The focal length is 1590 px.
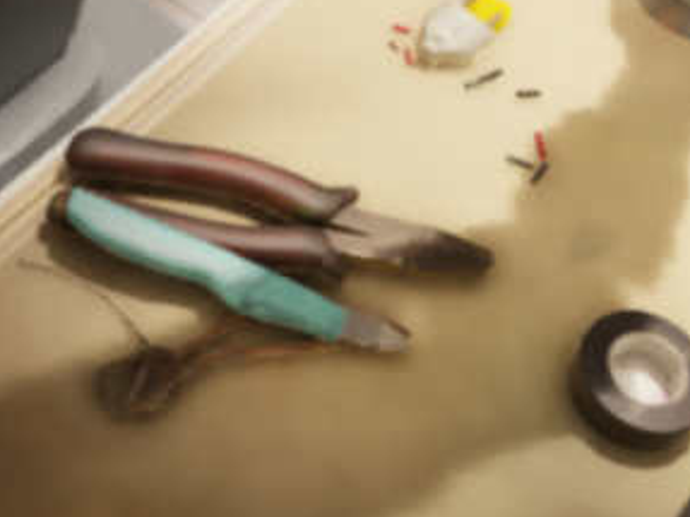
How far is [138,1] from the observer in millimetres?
1621

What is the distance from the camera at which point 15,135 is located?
1.382 meters

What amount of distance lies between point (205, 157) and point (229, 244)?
50 millimetres

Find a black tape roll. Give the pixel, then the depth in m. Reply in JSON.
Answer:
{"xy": [628, 352], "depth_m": 0.772}

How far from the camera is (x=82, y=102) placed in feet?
4.712

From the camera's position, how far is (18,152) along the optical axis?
1.379m

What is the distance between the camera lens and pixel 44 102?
141.0cm

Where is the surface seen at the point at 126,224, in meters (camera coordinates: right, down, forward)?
(-0.100, -0.015, 0.723)

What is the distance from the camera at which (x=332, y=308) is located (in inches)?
28.94

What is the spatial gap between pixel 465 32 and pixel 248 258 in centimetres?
20.1

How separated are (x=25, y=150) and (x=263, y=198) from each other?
67.2 cm

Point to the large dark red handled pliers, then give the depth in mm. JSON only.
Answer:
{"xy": [359, 236], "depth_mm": 764}

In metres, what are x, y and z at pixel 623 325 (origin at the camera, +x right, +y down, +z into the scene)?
(0.133, 0.032, 0.760)

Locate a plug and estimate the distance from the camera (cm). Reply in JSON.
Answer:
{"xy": [457, 30], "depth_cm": 85.7}

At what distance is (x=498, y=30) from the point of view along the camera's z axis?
2.882 feet

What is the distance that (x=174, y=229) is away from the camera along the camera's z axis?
73.1 cm
